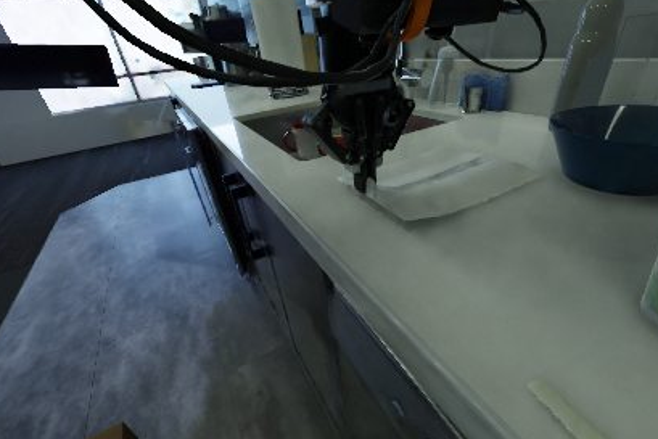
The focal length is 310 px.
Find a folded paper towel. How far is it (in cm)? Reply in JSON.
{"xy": [480, 179], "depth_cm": 40.0}
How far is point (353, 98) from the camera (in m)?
0.30
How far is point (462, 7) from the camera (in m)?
0.22
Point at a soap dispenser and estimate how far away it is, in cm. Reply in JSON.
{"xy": [443, 90], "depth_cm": 76.0}
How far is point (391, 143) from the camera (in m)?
0.35
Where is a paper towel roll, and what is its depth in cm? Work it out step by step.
Location: (283, 31)
Opposite edges: (256, 34), (299, 28)
Size in the image = sqrt((299 - 256)^2 + (34 - 28)^2) = 43 px
True size: about 15.5 cm
Depth = focal length * true size / size in the image = 310 * 15.5 / 43 = 111.7 cm
